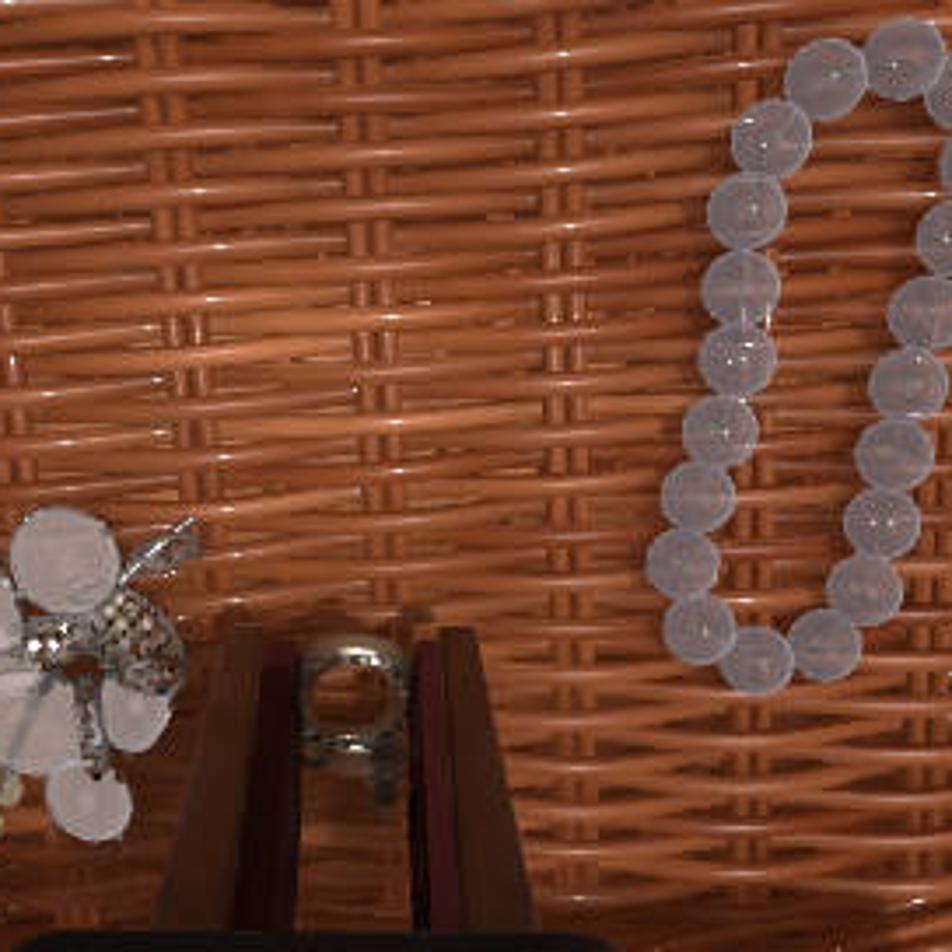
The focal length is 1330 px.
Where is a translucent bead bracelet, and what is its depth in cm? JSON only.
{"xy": [946, 89], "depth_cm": 13.0}
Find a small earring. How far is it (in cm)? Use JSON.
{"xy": [383, 768], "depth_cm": 13.7}
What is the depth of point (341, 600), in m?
0.158
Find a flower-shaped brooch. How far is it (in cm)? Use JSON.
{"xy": [57, 708], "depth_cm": 14.7}
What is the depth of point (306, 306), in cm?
14.7
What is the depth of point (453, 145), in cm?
14.0
